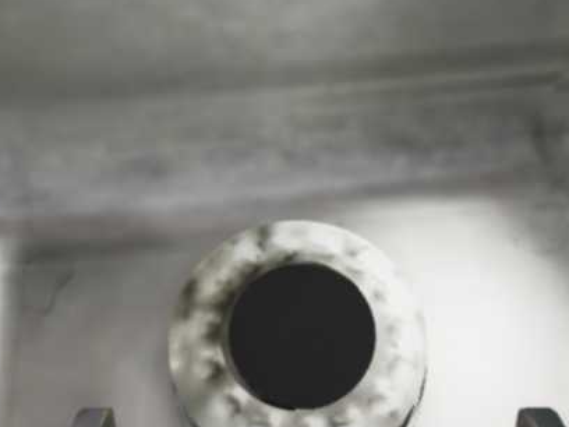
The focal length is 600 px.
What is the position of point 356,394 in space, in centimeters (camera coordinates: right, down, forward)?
(1.9, 4.8, 16.0)

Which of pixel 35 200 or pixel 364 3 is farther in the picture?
pixel 35 200

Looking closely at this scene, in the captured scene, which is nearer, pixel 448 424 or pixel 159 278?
pixel 448 424

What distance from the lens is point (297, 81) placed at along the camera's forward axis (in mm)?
207

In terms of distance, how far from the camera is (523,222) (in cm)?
22.5

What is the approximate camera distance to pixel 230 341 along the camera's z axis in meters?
0.167

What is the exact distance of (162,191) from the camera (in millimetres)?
222

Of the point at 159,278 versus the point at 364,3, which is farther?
the point at 159,278

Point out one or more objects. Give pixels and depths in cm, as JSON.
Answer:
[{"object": "sink drain strainer", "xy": [268, 381], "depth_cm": 16.1}]

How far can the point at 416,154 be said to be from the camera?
0.228 meters

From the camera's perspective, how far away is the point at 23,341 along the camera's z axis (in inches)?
7.78

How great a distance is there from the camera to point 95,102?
0.205 meters

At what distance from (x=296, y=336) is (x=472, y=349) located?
68 mm

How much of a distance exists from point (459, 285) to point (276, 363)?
3.20 inches

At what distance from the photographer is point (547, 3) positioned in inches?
7.47

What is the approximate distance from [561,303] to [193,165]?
5.51 inches

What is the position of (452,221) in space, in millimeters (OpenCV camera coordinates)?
(63, 3, 224)

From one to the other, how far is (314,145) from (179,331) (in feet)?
0.293
